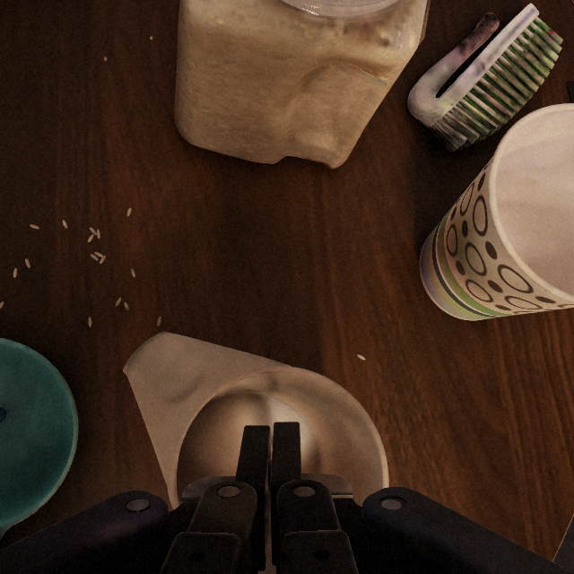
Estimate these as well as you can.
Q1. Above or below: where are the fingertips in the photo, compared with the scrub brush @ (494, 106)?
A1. Below.

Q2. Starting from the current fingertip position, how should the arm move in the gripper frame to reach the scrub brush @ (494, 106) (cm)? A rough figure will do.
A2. Right by 13 centimetres, up by 11 centimetres and forward by 24 centimetres.

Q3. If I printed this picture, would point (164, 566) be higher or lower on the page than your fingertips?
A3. Lower.

